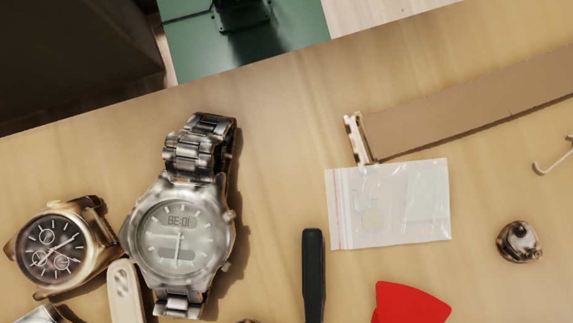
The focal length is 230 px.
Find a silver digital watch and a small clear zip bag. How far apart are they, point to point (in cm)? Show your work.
Silver digital watch: pixel (199, 231), depth ≈ 9.3 cm
Small clear zip bag: pixel (366, 205), depth ≈ 10.7 cm
Gap in the image plane ≈ 7.4 cm
Depth gap = 10.7 - 9.3 = 1.4 cm
Straight-line distance = √(gap in the image plane² + depth gap²) = √(7.4² + 1.4²) = 7.5 cm
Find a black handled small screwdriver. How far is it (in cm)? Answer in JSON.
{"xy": [313, 292], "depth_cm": 10.3}
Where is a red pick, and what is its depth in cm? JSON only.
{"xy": [411, 320], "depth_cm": 10.9}
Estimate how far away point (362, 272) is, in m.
0.11
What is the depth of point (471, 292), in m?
0.11
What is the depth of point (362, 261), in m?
0.11
